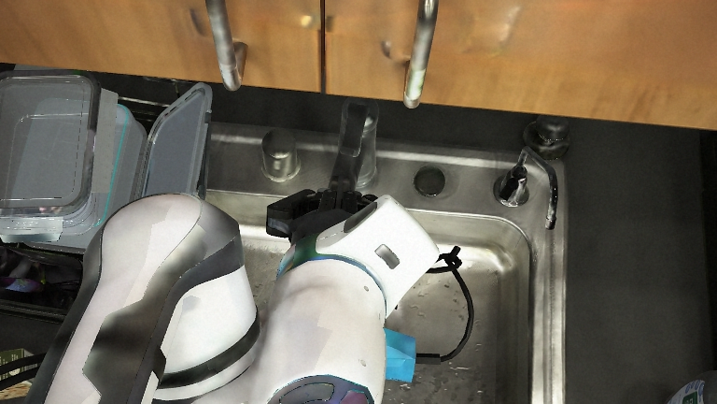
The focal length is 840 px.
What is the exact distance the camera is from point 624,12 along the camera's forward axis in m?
0.461

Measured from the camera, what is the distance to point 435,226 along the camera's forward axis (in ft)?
3.739

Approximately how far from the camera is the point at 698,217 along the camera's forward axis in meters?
1.097

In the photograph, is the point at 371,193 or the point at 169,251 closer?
the point at 169,251

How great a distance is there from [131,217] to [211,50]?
11.7 cm

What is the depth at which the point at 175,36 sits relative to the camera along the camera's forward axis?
1.711 ft

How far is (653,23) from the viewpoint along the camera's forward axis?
0.467 metres

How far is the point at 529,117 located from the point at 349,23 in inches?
27.46

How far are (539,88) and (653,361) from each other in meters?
0.601

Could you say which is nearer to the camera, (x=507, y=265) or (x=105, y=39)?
(x=105, y=39)

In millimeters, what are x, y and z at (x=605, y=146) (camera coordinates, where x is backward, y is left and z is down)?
(-1134, -334, -75)

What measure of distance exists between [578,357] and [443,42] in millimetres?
628

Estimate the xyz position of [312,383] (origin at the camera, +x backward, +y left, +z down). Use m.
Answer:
(-0.507, 0.028, 0.110)

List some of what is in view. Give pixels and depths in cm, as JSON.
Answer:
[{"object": "kitchen faucet", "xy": [353, 114], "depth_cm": 90.3}, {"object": "grey container lid", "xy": [188, 112], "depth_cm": 98.6}, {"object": "small tap", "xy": [551, 211], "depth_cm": 85.5}]

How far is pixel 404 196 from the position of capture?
1091 millimetres

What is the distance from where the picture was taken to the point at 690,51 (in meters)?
0.488

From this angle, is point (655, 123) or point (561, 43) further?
point (655, 123)

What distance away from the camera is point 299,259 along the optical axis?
2.048 feet
